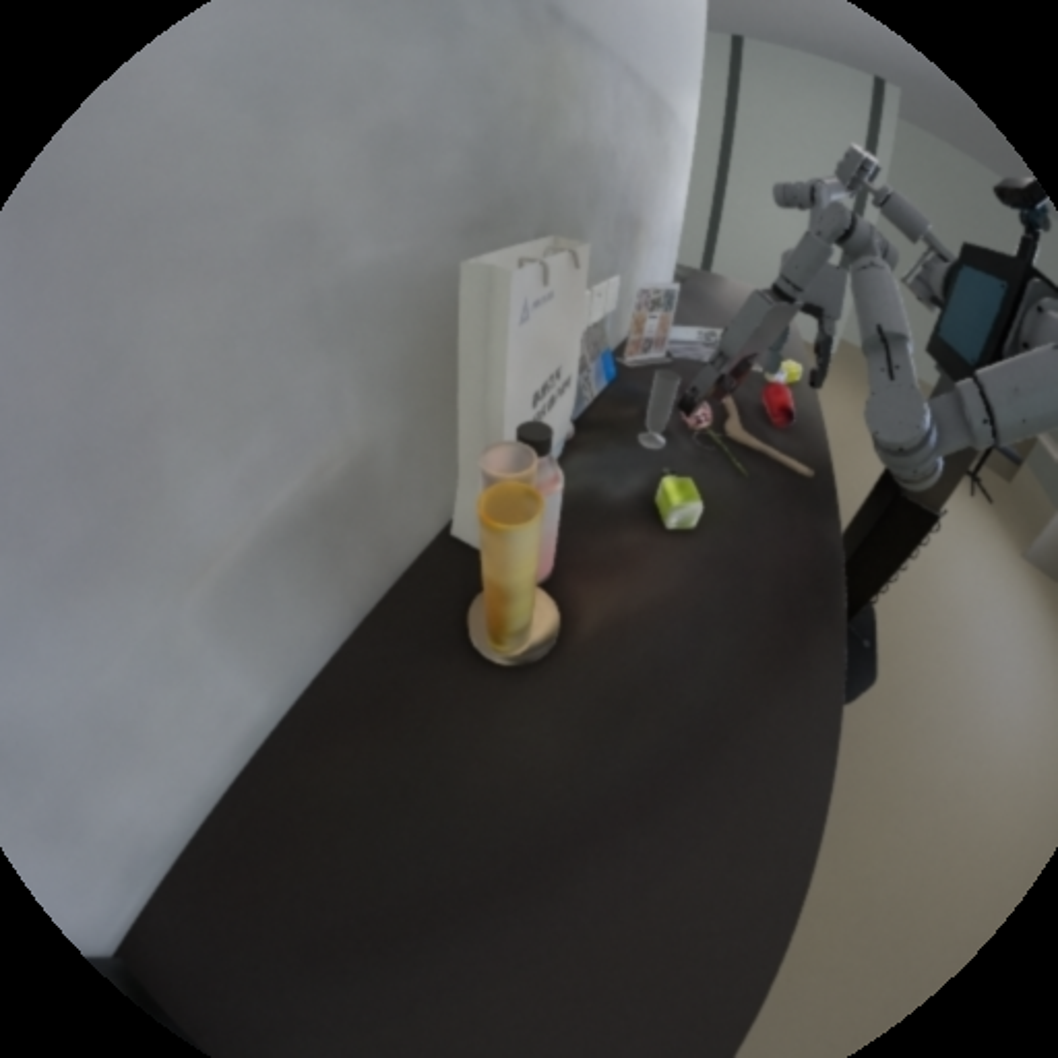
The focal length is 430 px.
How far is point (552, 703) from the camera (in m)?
0.43
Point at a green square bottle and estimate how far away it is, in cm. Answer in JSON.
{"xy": [676, 501], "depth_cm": 58.4}
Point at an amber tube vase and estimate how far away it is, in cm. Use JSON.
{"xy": [523, 509], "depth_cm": 34.5}
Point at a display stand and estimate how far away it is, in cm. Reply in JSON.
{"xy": [658, 323], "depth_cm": 96.4}
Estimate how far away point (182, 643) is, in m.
0.25
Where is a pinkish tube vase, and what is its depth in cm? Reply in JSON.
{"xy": [513, 468], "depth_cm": 38.5}
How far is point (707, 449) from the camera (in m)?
0.77
